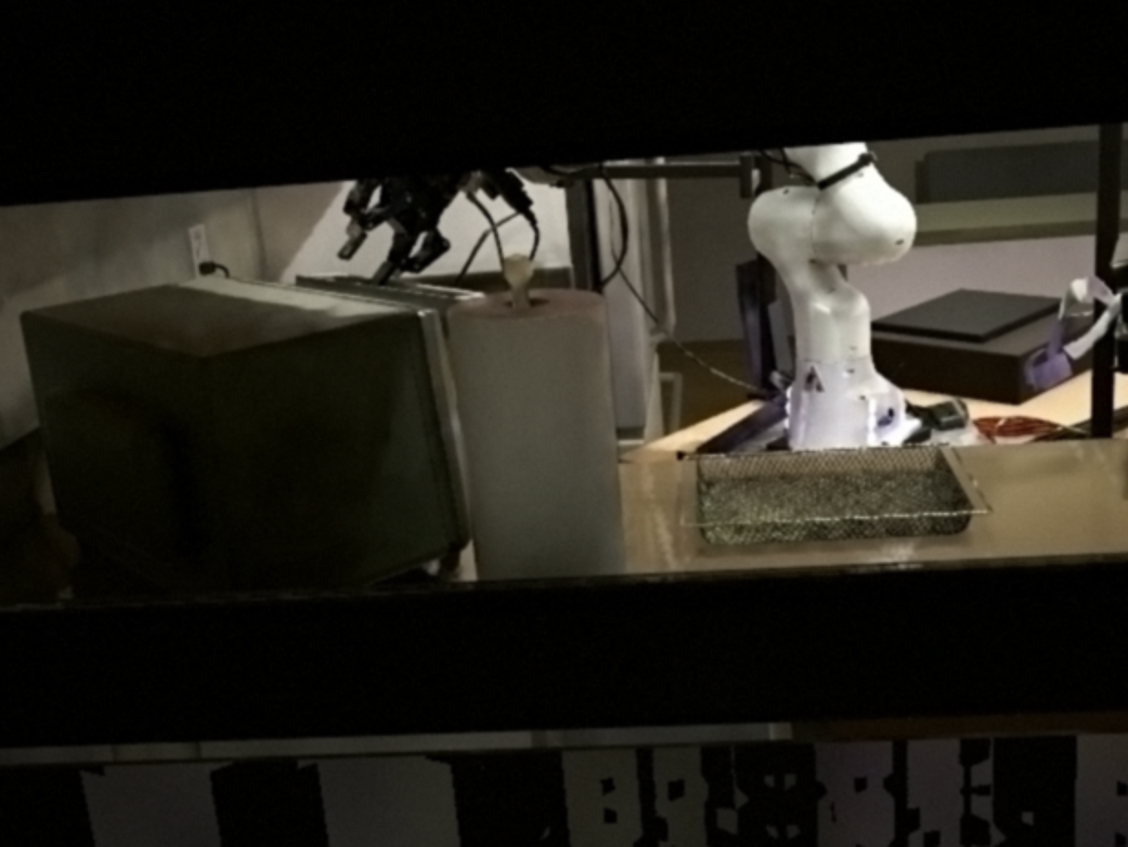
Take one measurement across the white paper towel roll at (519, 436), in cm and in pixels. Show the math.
Real size ≈ 13.0 cm
Edge pixels: (462, 441), (615, 428)
Size in the image = √((615 − 462)² + (441 − 428)²) = 154 px
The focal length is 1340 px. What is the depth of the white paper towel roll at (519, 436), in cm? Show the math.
Depth = focal length × real size ÷ size in the image = 1340 × 13.0 ÷ 154 = 113.1 cm
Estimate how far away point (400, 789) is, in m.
1.12
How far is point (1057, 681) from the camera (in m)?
1.04
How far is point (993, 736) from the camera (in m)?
1.06
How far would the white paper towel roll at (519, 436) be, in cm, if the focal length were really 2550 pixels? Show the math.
Depth = focal length × real size ÷ size in the image = 2550 × 13.0 ÷ 154 = 215.3 cm
